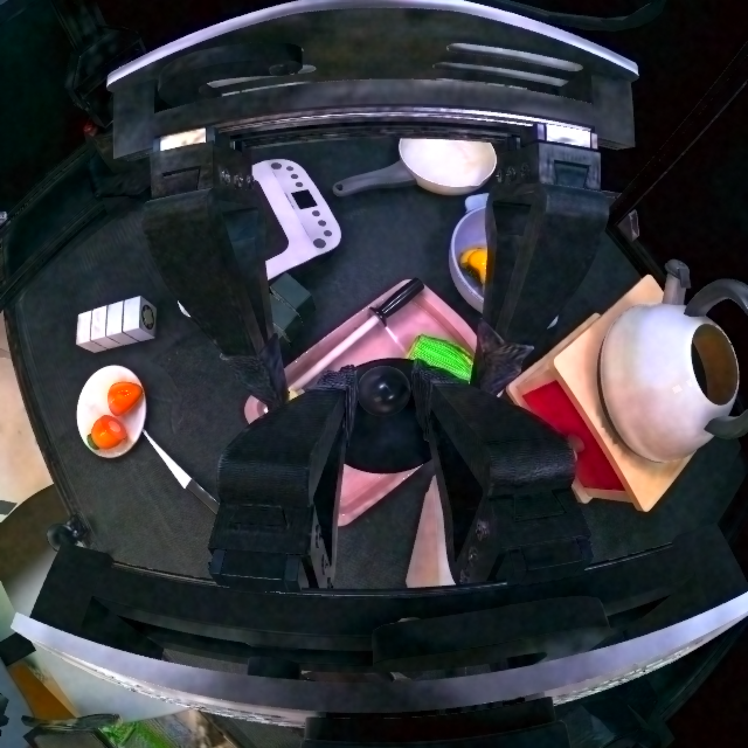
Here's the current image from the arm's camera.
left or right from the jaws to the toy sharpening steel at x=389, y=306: right
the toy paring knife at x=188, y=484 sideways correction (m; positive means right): -0.179
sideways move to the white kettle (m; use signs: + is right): +0.189
